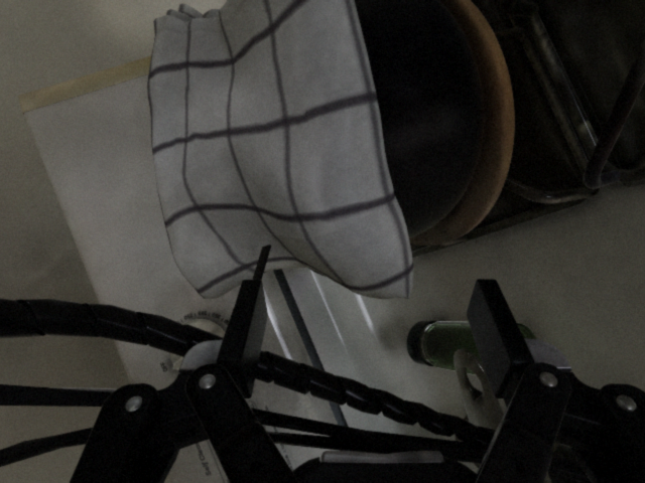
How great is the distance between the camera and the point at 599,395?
0.098 meters

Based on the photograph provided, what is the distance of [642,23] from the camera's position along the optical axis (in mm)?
178

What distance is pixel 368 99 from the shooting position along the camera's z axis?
0.133 m

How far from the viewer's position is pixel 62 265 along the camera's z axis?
0.543 metres

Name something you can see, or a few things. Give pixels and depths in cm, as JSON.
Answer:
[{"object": "white checked tea towel", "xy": [300, 116], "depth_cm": 14.0}]

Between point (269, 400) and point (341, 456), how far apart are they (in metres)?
0.291

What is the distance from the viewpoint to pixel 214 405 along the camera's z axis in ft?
0.332

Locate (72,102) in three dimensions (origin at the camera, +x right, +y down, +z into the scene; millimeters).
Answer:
(-242, -136, 378)

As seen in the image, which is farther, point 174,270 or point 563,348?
point 174,270

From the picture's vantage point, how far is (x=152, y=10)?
681 millimetres

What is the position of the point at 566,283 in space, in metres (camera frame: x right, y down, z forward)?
(0.166, 0.028, 0.244)

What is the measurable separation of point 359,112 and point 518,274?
0.210 m

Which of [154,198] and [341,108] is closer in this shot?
[341,108]

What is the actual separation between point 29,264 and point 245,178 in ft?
1.670

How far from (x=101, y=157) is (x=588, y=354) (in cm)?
44.6

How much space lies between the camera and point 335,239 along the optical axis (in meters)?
0.151

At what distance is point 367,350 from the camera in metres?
0.444

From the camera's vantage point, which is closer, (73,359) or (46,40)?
(73,359)
